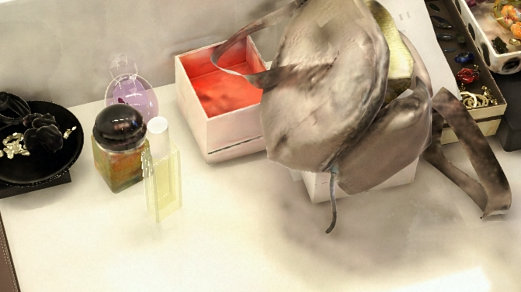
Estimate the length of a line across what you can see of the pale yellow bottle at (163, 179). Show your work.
Actual size: about 3.3 cm
Opposite edges: (143, 182), (181, 178)
Size in pixels = sqrt((181 - 143)^2 + (182 - 178)^2) = 38 px
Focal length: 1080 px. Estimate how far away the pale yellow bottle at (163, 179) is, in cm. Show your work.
Distance = focal length * actual size / size in pixels = 1080 * 3.3 / 38 = 93.8 cm
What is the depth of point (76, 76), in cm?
101.5
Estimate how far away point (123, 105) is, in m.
0.94
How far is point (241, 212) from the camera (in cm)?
96.1
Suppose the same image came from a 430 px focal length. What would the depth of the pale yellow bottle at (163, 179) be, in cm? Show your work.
Distance = focal length * actual size / size in pixels = 430 * 3.3 / 38 = 37.3 cm
